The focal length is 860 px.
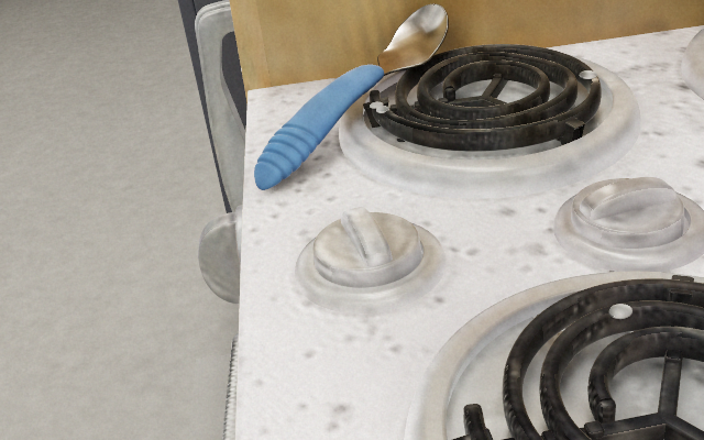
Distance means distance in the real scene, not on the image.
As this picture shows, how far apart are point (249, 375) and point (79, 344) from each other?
1.10 m

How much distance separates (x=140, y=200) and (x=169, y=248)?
0.20 meters

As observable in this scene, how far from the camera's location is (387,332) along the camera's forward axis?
276 mm

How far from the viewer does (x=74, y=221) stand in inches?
63.53

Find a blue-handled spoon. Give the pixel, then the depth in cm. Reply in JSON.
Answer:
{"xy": [416, 28], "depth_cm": 42.7}

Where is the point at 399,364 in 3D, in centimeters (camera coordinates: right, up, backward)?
(1.5, -4.4, -26.2)

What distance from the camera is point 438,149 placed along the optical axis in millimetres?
356

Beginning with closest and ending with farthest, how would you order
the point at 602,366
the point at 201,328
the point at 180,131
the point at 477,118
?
the point at 602,366
the point at 477,118
the point at 201,328
the point at 180,131

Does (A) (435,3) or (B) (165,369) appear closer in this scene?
(A) (435,3)

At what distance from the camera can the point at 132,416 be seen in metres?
1.15

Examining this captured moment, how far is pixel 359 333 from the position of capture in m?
0.28

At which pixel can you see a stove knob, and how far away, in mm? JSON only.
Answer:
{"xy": [385, 251], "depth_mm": 288}

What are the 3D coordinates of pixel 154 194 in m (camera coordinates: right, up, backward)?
(-0.384, 0.050, -1.669)

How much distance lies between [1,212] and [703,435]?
5.441 feet

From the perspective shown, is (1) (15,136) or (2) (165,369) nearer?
(2) (165,369)

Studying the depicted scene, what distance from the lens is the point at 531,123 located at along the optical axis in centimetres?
34.7

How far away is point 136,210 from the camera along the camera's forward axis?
1.62 meters

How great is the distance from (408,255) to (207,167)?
4.867 feet

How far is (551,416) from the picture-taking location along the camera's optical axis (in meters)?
0.21
